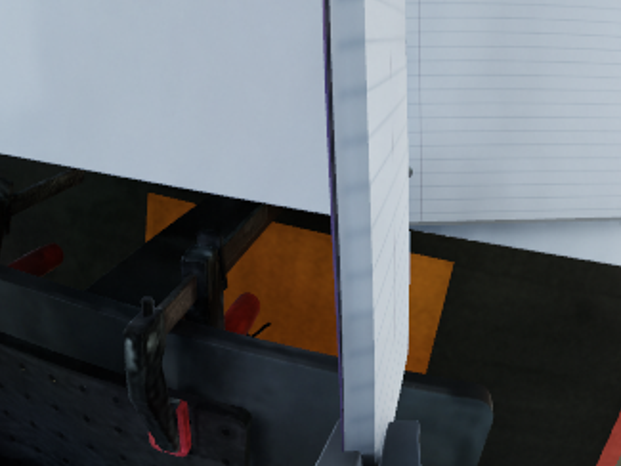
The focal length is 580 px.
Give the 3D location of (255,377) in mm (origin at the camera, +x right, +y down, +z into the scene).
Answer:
(-34, 84, 334)

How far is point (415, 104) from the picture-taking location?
10.89 inches

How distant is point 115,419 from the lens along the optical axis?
0.355 meters

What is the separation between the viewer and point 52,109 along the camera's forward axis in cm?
34.5

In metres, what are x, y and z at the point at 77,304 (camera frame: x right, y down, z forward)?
(-0.150, 0.045, 0.347)

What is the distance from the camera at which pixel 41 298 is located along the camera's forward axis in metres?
0.352

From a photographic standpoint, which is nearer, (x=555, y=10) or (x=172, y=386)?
(x=555, y=10)

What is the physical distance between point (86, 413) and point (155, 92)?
0.212 meters

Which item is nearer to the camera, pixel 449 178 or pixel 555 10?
pixel 555 10

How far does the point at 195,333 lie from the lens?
0.341 m

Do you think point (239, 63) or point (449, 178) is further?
point (239, 63)

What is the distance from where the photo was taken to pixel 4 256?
131.9 cm

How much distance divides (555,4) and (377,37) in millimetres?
208

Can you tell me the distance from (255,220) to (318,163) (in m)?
0.181

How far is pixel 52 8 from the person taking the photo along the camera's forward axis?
1.062 feet

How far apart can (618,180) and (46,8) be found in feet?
1.168

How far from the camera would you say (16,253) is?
130.5cm
